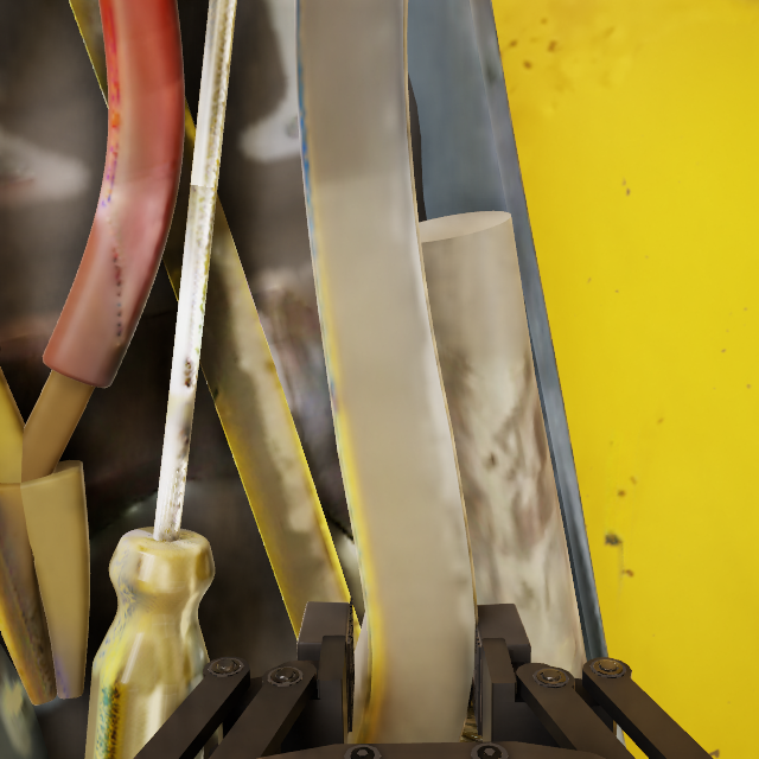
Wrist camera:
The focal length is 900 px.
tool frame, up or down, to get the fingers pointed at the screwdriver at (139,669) It's down in the gripper's frame.
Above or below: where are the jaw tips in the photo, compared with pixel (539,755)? In the photo, the jaw tips are above pixel (539,755).
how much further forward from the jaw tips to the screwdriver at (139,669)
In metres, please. 0.027 m along the approach axis.
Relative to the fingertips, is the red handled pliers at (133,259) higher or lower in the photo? In the photo, the red handled pliers at (133,259) appears higher than the fingertips.
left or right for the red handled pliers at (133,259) Left, as far as I can tell.
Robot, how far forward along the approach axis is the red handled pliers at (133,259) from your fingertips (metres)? About 0.037 m, forward only.
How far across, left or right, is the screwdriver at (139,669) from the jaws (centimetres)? 6.1 cm left.
